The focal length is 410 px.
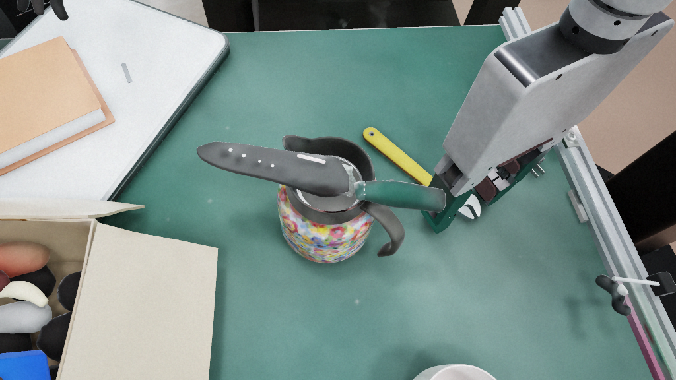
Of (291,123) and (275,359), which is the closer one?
(275,359)

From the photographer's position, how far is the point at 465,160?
0.35 metres

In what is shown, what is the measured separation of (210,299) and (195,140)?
0.812ft

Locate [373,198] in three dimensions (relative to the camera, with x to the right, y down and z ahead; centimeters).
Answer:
(3.4, 0.8, 39.0)

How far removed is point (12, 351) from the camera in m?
0.40

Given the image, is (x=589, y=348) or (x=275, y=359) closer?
(x=275, y=359)

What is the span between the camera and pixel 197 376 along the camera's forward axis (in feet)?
1.28

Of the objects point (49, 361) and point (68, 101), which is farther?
point (68, 101)

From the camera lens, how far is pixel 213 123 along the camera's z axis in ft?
1.94

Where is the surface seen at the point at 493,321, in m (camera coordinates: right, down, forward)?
(0.187, 0.158, 0.490)

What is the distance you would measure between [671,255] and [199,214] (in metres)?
1.21

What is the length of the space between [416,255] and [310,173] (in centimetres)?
20.0

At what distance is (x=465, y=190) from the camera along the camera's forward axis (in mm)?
406

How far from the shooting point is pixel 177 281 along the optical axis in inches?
16.25

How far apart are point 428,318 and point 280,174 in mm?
250

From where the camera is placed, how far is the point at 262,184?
0.55 meters

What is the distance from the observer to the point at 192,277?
425mm
